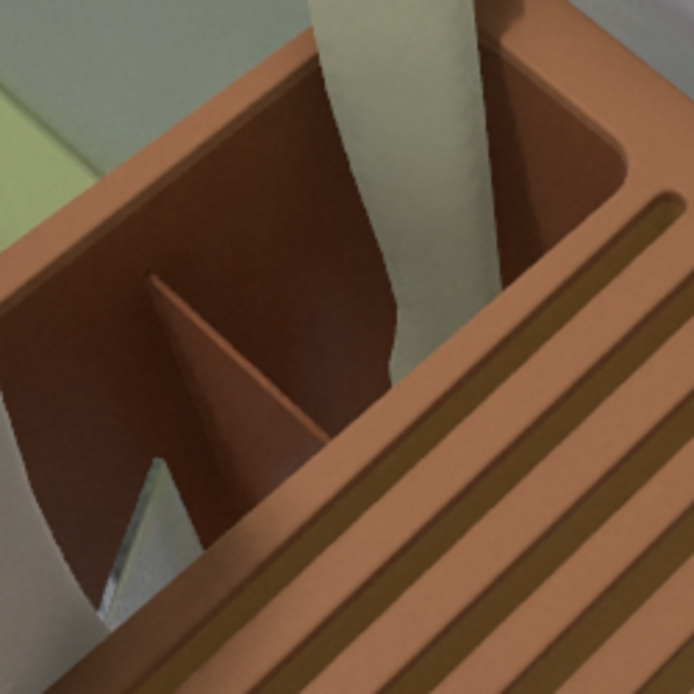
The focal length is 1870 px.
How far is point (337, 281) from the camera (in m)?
0.337
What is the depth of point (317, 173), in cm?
30.8
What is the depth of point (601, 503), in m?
0.255
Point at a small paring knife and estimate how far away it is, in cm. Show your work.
Pixel: (423, 87)
Edges: (339, 128), (482, 106)
Size in pixels = sqrt((482 - 339)^2 + (128 - 106)^2) = 145 px
Real size ≈ 2.2 cm
Distance from the camera = focal length * real size / size in pixels = 1870 * 2.2 / 145 = 28.4 cm
